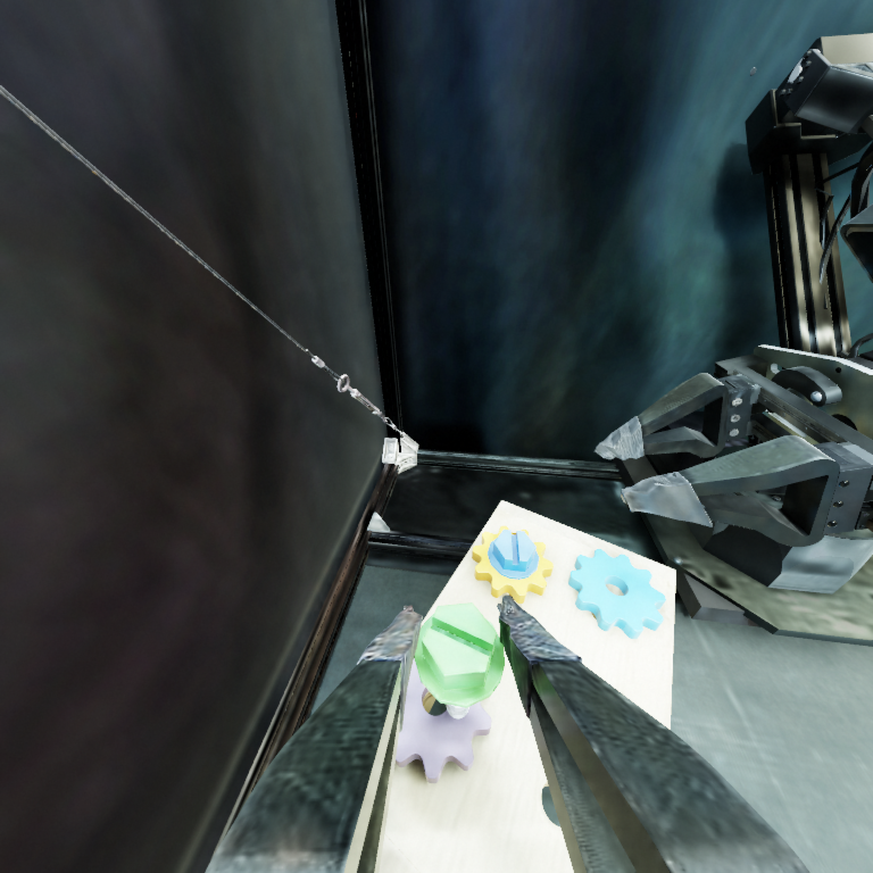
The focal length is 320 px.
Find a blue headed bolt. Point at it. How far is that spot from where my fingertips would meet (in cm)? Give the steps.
Where the fingertips would meet: pixel (458, 609), depth: about 12.4 cm
Blue headed bolt: pixel (508, 563), depth: about 20.5 cm
Ahead = object depth - fingertip depth = 20.5 - 12.4 = 8.1 cm
Right of the fingertips: about 3.7 cm
Down from the fingertips: about 1.4 cm
Total distance = sqrt(ahead^2 + right^2 + down^2) = sqrt(8.1^2 + 3.7^2 + 1.4^2) = 9.0 cm
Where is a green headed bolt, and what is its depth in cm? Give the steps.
Position in the image: (458, 641)
Edge pixels: (425, 686), (493, 625)
Span in the image = sqrt((493 - 425)^2 + (686 - 625)^2) = 91 px
Real span: about 3.1 cm
Depth = focal length * real span / span in the image = 320 * 3.1 / 91 = 10.9 cm
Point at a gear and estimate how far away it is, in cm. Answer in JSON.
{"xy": [497, 582], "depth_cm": 20.4}
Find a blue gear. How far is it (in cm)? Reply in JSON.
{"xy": [618, 574], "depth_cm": 20.7}
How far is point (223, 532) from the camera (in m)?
0.19
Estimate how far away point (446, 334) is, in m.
0.42
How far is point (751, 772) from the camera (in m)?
0.23
